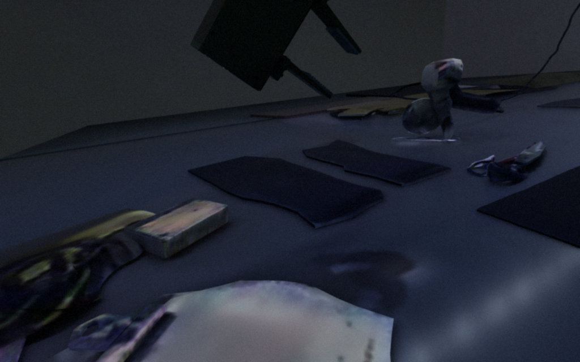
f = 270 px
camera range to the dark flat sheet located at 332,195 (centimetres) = 46
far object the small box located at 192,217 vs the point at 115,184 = point at 115,184
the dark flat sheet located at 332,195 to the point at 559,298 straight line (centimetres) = 29
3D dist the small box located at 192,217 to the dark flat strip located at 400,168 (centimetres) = 41
